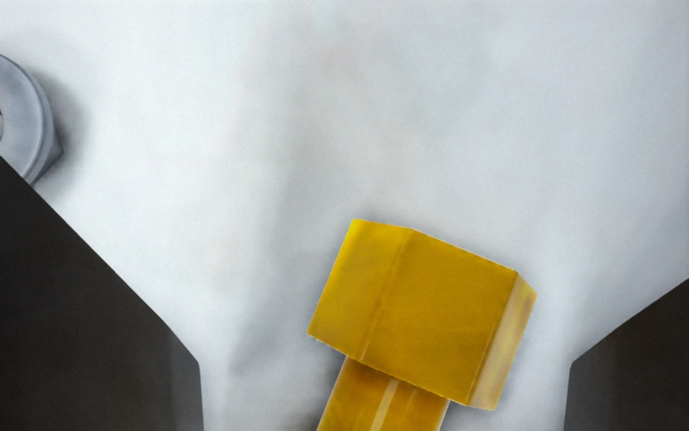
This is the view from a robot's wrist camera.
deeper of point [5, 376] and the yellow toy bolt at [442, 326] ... The yellow toy bolt at [442, 326].
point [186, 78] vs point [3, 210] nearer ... Point [3, 210].
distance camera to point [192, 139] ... 11 centimeters.
